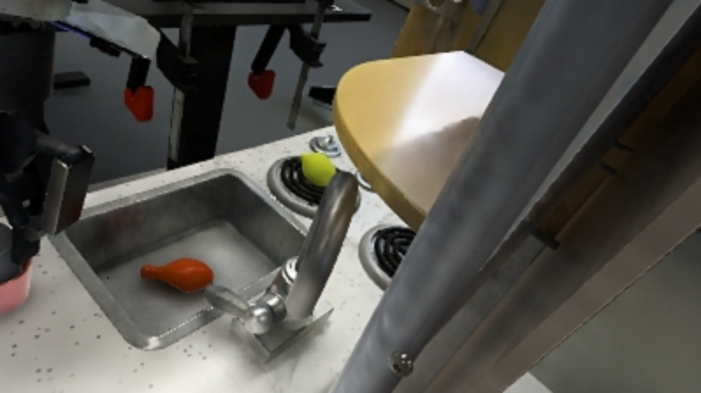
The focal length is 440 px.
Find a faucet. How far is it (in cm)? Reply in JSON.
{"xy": [338, 199], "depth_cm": 25.9}
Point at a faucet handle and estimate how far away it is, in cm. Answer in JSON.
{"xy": [260, 318], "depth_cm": 35.7}
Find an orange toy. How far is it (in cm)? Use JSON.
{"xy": [174, 274], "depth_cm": 48.6}
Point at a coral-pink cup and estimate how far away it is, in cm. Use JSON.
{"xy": [6, 297], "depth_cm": 33.9}
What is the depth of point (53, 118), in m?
1.496
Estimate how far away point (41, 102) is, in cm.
27.3
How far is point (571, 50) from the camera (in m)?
0.103
